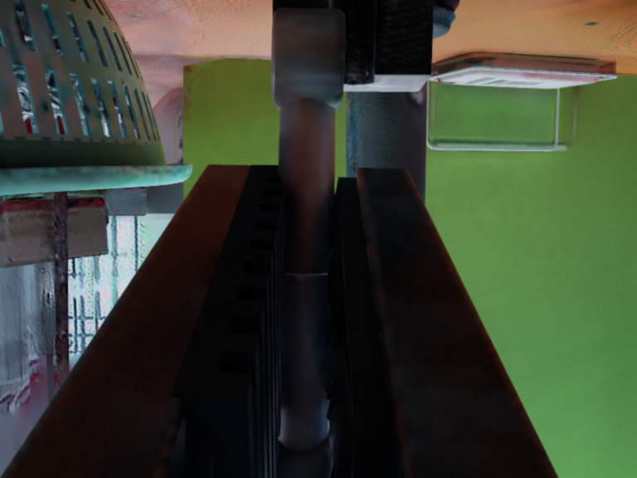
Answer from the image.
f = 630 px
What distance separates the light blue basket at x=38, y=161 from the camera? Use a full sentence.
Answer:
From the look of it, the light blue basket at x=38, y=161 is 19.4 cm from the camera.
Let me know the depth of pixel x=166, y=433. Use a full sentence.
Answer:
The distance between the lens and pixel x=166, y=433 is 3.1 cm.
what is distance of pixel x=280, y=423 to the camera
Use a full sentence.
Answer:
Looking through the camera, pixel x=280, y=423 is about 6.6 cm away.
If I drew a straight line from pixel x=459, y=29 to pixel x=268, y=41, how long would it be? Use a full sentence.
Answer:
distance from pixel x=459, y=29 to pixel x=268, y=41 is roughly 13.6 cm
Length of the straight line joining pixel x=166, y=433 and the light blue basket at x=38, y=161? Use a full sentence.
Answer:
As the crow flies, pixel x=166, y=433 to the light blue basket at x=38, y=161 is 18.5 cm.
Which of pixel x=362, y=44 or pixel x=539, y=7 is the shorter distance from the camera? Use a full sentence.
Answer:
Between pixel x=362, y=44 and pixel x=539, y=7, the one closer to the camera is pixel x=362, y=44.
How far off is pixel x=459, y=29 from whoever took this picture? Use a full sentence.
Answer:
Pixel x=459, y=29 has a depth from the camera of 39.9 cm.
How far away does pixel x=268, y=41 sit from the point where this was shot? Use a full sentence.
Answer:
The camera depth at pixel x=268, y=41 is 45.0 cm.
